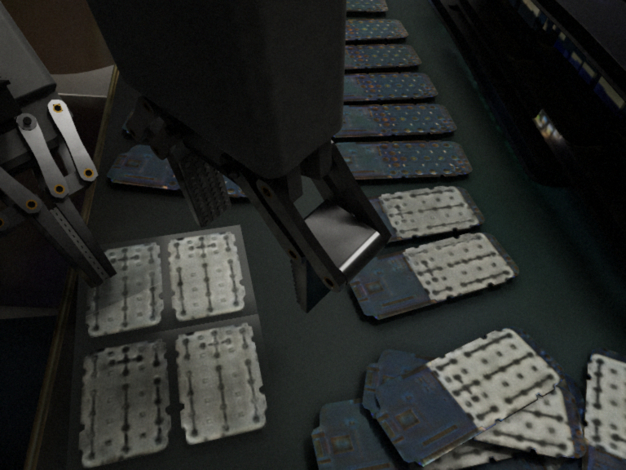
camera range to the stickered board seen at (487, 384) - 0.30 m
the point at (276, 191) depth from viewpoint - 0.18 m
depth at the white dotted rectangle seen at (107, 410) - 0.28 m
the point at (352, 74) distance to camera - 0.51 m
